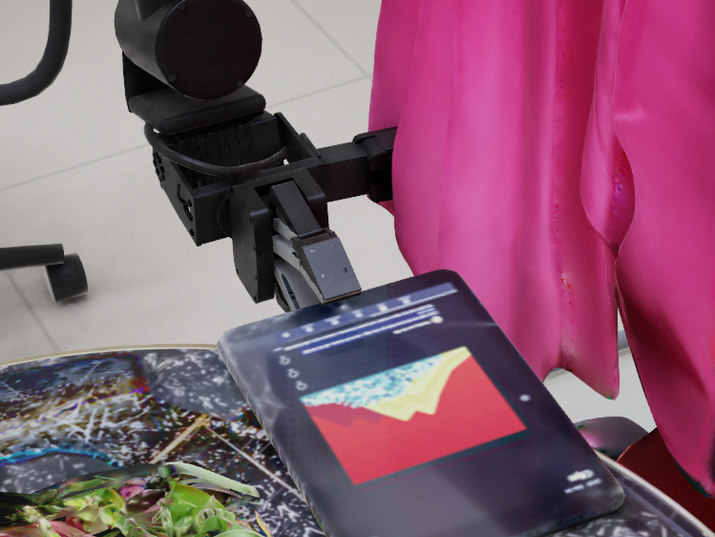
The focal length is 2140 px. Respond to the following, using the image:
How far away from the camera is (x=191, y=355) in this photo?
1378 millimetres

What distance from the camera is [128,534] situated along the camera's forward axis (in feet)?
3.943

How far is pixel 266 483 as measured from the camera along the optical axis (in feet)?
4.214

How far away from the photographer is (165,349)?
4.539ft

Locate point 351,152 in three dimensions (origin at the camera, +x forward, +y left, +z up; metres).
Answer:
(1.516, 0.004, 0.082)

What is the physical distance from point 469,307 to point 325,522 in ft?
0.705

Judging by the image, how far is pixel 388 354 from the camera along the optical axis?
136.1cm

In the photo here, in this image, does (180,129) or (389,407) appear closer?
(389,407)

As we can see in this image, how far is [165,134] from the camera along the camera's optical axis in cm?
150.9

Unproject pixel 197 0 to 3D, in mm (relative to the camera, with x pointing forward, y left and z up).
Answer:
(1466, 110, 184)

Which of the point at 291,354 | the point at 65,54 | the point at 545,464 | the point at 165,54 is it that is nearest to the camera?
the point at 545,464

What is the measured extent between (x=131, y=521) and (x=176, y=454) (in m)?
0.104

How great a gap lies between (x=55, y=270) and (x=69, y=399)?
1249 millimetres

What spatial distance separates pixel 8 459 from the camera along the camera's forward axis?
1.306m

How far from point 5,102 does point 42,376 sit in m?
0.921

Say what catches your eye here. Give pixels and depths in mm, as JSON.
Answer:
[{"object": "black tablet", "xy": [452, 418], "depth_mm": 1313}, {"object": "office chair", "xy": [66, 279], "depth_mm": 2582}, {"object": "salad greens", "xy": [140, 532], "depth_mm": 1197}, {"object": "leaf", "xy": [56, 505], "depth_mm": 1235}]

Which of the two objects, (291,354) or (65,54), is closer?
(291,354)

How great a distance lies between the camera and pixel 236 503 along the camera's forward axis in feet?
4.172
